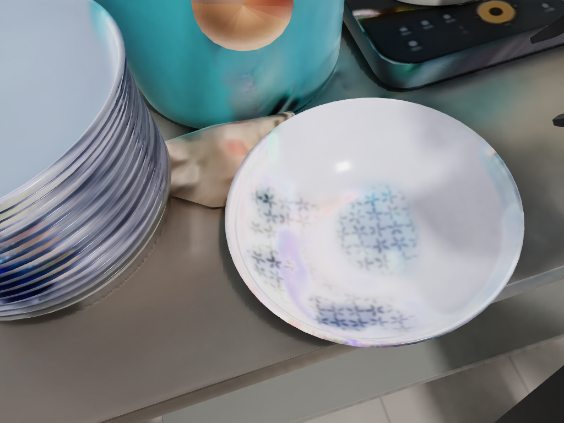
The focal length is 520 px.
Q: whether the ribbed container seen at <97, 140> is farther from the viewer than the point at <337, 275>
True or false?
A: False
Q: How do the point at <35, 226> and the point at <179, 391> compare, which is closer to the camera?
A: The point at <35, 226>
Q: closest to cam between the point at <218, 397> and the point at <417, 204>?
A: The point at <417, 204>
